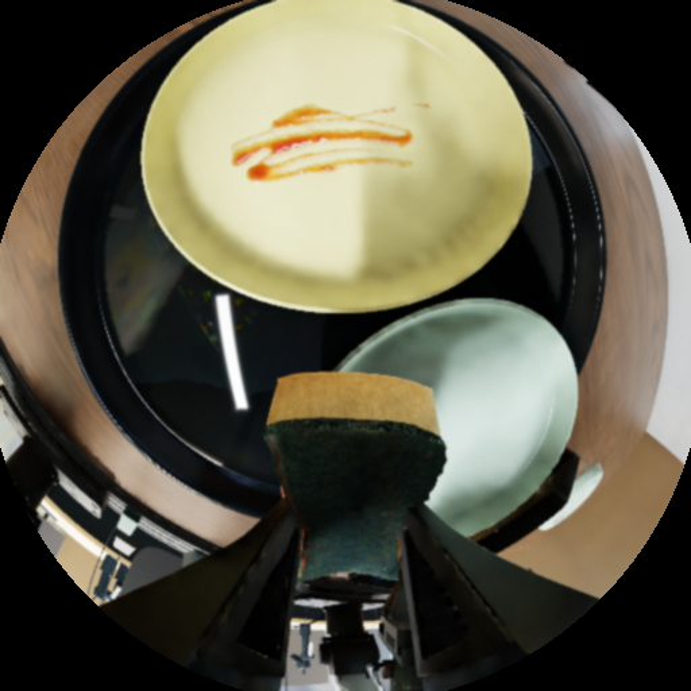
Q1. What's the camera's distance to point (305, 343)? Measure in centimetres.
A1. 12.3 centimetres.

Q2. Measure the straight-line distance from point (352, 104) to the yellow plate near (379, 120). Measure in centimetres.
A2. 1.6 centimetres.

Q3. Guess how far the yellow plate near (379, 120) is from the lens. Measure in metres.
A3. 0.082 metres.

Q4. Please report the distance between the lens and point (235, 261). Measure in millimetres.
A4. 97 millimetres.

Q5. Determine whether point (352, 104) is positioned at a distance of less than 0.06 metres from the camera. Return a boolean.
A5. False

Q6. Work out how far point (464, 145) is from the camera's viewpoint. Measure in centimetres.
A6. 8.7 centimetres.

